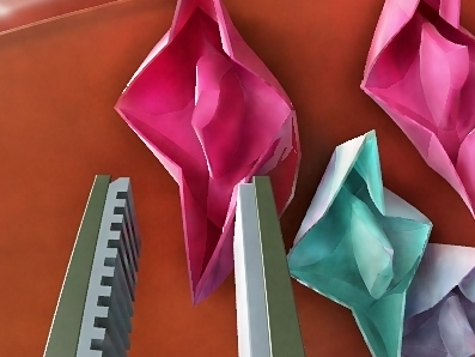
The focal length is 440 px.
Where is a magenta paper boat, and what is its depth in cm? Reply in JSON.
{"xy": [213, 131], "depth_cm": 9.6}
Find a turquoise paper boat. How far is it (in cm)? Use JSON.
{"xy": [359, 240], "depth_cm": 10.8}
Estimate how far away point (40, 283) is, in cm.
11.7
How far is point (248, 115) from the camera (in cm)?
11.1
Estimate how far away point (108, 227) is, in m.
0.079
